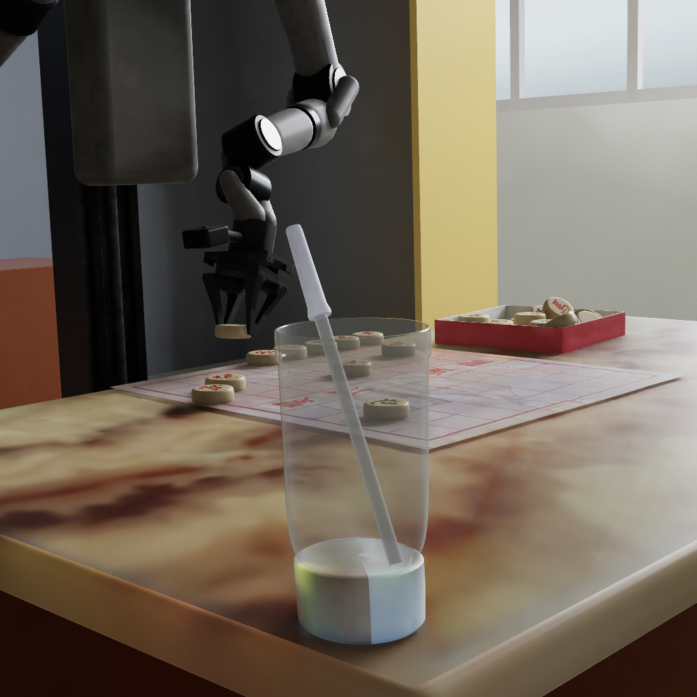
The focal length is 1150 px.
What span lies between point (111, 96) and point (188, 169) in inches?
6.22

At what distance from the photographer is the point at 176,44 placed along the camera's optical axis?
5.394 feet

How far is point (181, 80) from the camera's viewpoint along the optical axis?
5.430ft

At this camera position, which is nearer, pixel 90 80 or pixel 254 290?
pixel 254 290

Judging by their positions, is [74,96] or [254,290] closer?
[254,290]

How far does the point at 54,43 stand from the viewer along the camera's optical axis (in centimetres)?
170.4

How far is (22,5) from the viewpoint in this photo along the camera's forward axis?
1.45 metres

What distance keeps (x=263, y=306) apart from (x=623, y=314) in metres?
0.54

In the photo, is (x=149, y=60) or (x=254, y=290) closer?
(x=254, y=290)

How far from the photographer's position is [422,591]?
614 millimetres

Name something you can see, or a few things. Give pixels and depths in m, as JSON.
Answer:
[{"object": "chess board sheet", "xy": [485, 402], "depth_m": 1.195}, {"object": "clear cup", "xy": [364, 453], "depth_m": 0.577}, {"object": "white straw", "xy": [307, 276], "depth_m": 0.639}, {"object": "red box", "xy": [509, 335], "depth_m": 1.556}]

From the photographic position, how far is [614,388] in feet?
4.11

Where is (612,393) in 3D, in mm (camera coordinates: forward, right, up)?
(1223, 282, -48)

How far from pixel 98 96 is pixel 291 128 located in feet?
0.89

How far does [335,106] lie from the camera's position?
5.517ft

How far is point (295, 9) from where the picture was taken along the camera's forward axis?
1684mm

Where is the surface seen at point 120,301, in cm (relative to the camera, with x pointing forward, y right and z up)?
(175.3, -34.9, 7.1)

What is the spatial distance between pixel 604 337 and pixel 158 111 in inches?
27.85
